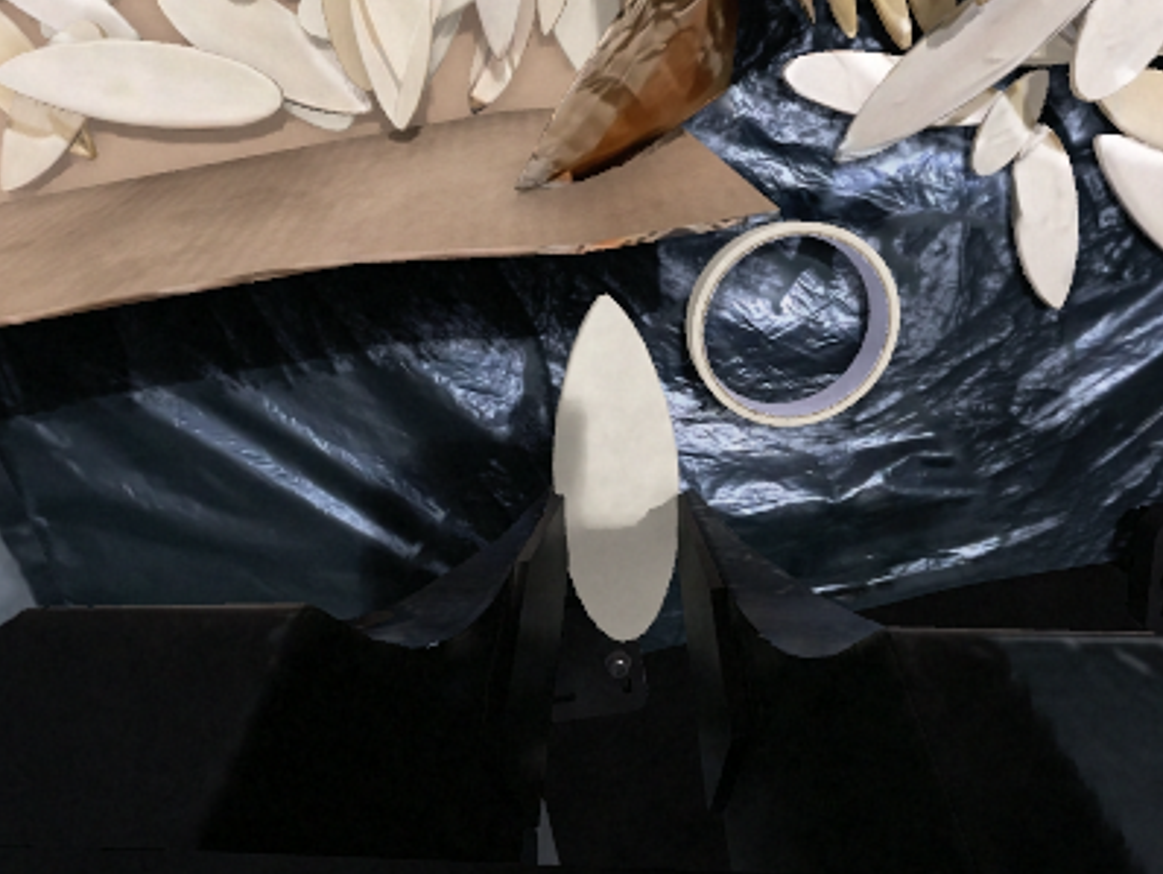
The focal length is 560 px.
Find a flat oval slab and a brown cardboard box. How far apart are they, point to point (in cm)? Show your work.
Flat oval slab: pixel (217, 21), depth ≈ 22.2 cm
Brown cardboard box: pixel (229, 203), depth ≈ 20.4 cm
Offset in the image plane ≈ 7.8 cm
Depth offset = 22.2 - 20.4 = 1.8 cm
Total distance = √(offset in the image plane² + depth offset²) = √(7.8² + 1.8²) = 8.0 cm
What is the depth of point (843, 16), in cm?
22.9
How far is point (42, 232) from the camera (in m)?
0.21
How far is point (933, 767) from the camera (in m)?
0.03
